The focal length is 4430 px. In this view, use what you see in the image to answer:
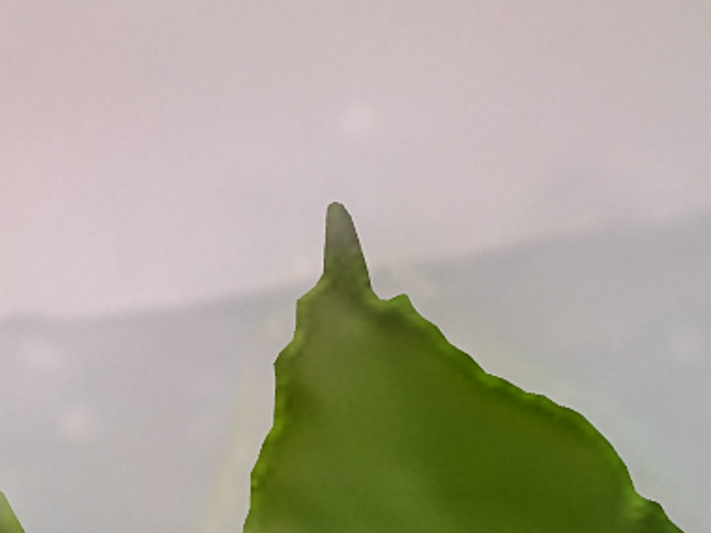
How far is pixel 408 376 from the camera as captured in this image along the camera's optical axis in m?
0.462

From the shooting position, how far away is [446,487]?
18.26 inches

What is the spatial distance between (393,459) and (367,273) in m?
0.020

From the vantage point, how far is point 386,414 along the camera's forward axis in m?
0.465

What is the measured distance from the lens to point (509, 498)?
18.18 inches

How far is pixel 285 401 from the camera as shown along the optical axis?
1.538ft

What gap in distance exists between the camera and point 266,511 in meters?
0.472

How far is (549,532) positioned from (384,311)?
0.094 feet

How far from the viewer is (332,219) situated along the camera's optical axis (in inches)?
18.06

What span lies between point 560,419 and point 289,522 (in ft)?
0.107

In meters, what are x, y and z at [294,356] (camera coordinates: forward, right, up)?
(0.467, -0.006, -0.009)

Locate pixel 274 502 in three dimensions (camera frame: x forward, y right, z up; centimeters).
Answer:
(47.2, -0.9, -2.5)

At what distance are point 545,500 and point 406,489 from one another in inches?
0.60

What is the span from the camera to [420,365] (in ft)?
1.513

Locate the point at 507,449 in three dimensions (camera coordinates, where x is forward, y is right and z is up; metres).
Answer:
(0.461, 0.016, -0.019)

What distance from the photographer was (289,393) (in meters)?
0.469
